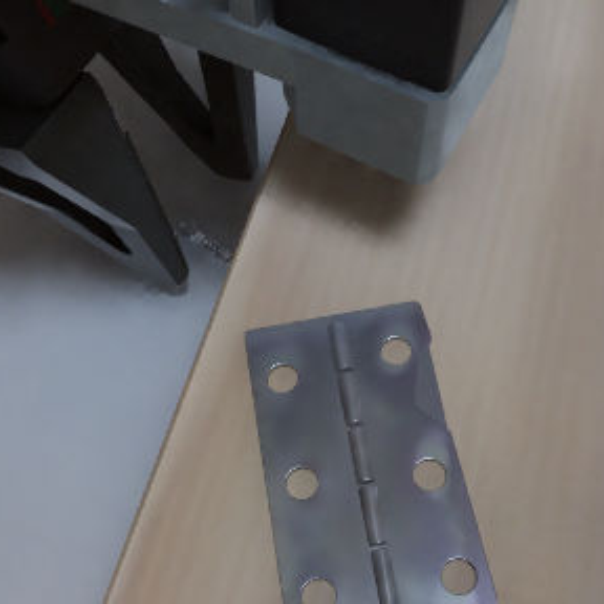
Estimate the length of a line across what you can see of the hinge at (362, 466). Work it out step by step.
Real size ~ 3.2 cm
Edge pixels: (266, 483), (456, 451)
Size in the image = sqrt((456 - 266)**2 + (483 - 451)**2) = 193 px
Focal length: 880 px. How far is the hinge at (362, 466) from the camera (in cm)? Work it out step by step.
Depth = focal length * real size / size in the image = 880 * 3.2 / 193 = 14.6 cm
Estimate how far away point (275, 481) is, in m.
0.14
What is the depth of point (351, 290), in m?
0.16
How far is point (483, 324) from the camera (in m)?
0.16
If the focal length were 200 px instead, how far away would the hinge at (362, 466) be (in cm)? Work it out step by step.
Depth = focal length * real size / size in the image = 200 * 3.2 / 193 = 3.3 cm
